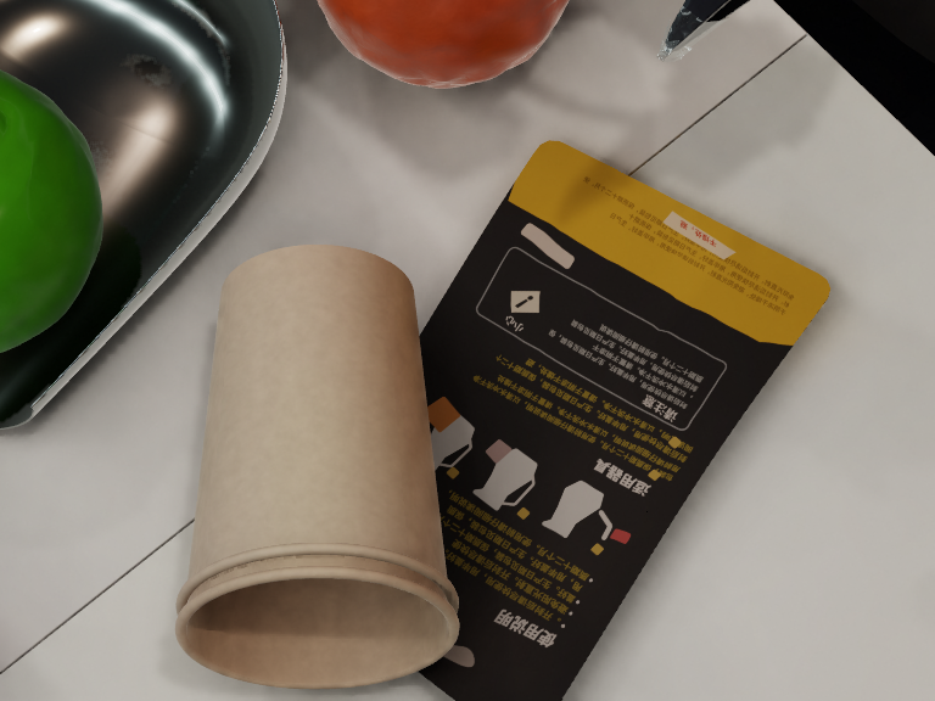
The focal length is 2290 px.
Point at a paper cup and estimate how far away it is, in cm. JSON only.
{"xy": [339, 618], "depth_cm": 61.4}
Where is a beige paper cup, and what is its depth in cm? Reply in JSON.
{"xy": [292, 402], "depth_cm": 57.7}
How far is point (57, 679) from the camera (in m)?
0.62
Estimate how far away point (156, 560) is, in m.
0.63
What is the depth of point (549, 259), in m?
0.65
